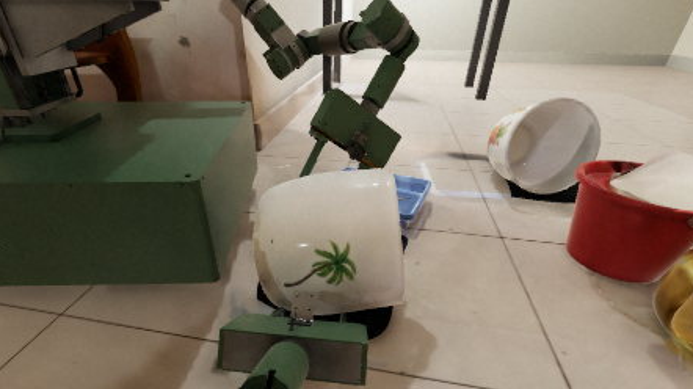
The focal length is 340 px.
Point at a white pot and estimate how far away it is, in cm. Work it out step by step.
Position in the image: (331, 242)
Edge pixels: (254, 250), (401, 236)
Size in pixels = sqrt((401 - 254)**2 + (250 - 236)**2) = 148 px
Physical size ~ 20.0 cm
Depth = focal length * physical size / size in pixels = 340 * 20.0 / 148 = 45.9 cm
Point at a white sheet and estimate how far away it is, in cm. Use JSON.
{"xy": [690, 184], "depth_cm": 60.3}
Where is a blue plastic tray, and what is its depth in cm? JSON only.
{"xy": [416, 193], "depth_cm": 94.8}
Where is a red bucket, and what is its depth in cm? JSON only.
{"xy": [599, 214], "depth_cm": 63.3}
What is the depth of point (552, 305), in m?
0.608
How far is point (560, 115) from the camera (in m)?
0.964
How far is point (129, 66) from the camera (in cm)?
107.8
